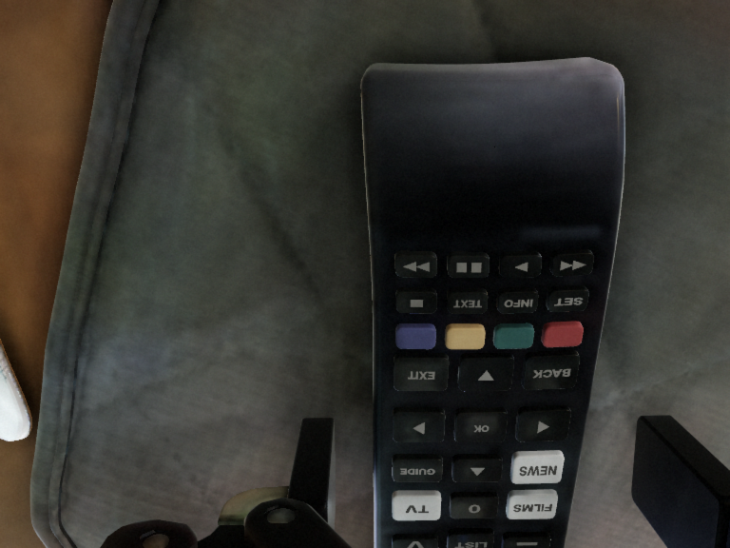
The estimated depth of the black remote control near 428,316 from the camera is 13 cm.
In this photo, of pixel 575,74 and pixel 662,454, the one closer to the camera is pixel 575,74.
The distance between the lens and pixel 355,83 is 13 cm.
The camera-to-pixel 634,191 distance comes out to 14 cm.
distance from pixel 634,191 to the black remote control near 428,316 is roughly 5 cm
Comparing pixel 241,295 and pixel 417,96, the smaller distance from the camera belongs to pixel 417,96.
